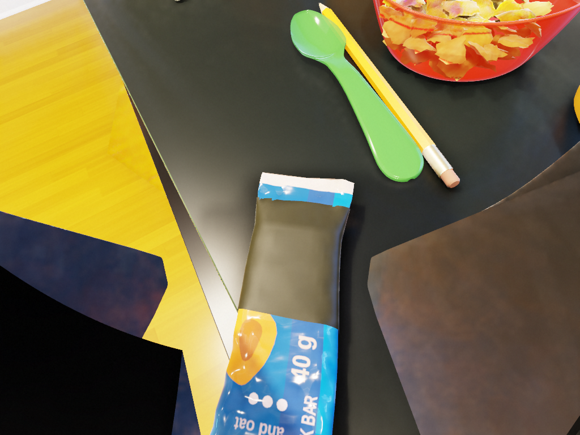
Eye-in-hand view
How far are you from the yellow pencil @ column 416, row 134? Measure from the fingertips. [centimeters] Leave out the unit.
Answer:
12.0
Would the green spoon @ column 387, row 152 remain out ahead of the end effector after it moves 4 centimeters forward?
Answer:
yep
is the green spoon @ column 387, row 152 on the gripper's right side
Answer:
yep
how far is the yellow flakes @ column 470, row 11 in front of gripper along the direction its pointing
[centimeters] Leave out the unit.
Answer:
14.6
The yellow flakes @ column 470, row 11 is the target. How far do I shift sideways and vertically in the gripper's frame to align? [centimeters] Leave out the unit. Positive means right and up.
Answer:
[11.2, 7.5]
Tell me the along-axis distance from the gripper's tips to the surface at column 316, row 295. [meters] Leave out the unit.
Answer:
0.015
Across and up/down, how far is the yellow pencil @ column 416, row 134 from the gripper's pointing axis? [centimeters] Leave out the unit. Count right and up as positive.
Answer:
[7.4, 1.8]
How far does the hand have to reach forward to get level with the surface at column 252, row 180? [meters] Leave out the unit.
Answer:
0.086
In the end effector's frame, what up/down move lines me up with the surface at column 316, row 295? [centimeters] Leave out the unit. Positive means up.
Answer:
-2.4
